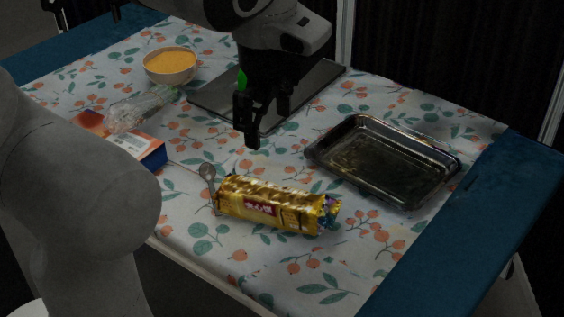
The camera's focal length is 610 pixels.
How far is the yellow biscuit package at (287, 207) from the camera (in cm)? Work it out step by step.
Physical size ≈ 20.4 cm
Edge pixels: (215, 191), (335, 218)
Size in the image = √((335 - 215)² + (218 - 191)²) = 123 px
Distance from the camera = focal length · physical size / size in the image = 610 · 20.4 / 123 = 101.2 cm
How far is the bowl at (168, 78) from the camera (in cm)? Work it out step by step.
Physical size ≈ 12.0 cm
Edge pixels: (143, 66), (197, 66)
Size in the image = 197 - 143 = 54 px
Distance from the camera = focal length · physical size / size in the image = 610 · 12.0 / 54 = 135.6 cm
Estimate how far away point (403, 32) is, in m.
1.452
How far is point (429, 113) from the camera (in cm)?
126.5
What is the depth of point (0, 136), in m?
0.487
